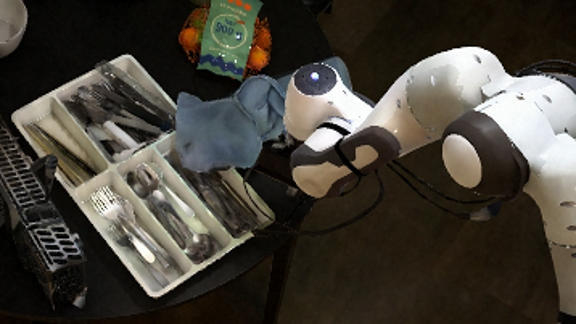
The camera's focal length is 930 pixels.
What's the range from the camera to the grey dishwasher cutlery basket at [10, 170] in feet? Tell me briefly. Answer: That's 5.7ft.
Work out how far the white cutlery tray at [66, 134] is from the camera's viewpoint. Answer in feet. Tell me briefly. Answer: The white cutlery tray at [66, 134] sits about 6.1ft away.
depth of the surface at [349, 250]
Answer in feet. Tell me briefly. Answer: Looks like 8.7ft.
